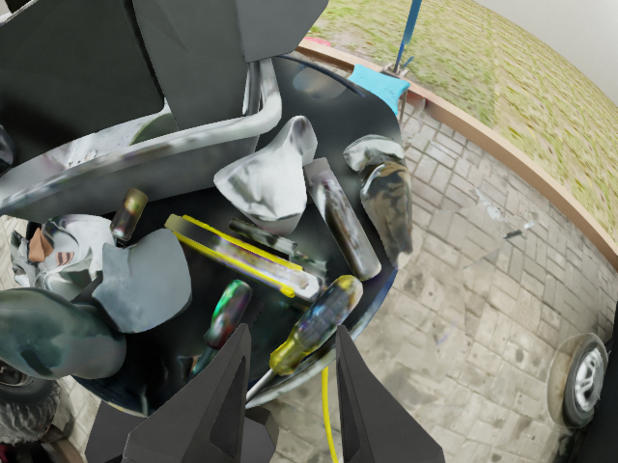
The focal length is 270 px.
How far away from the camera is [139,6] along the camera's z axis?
11.9 centimetres

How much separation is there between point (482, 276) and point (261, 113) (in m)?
1.353

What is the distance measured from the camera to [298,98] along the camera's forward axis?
371mm

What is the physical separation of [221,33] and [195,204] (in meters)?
0.185

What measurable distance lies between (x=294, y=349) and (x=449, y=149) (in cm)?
165.9

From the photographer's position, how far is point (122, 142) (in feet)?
1.060

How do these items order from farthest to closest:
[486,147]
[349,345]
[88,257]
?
[486,147] > [88,257] > [349,345]

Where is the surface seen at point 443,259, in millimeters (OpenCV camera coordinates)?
(639, 135, 1180)

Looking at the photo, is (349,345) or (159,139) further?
(159,139)

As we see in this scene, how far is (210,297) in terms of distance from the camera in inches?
9.77

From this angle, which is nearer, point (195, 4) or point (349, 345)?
point (349, 345)

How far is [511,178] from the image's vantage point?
142.9 cm

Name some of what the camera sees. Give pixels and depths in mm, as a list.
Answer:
- box cutter (276, 267): 221 mm
- grey rag (131, 291): 185 mm
- black wheel (584, 357): 804 mm
- camouflage rag (394, 224): 263 mm
- short dark cylinder (133, 212): 211 mm

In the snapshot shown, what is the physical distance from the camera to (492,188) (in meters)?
1.381

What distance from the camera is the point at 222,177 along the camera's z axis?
221mm

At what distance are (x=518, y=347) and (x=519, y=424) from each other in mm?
422

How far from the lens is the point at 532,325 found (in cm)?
103.8

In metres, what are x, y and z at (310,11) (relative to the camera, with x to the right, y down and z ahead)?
(0.001, -0.184, 0.175)
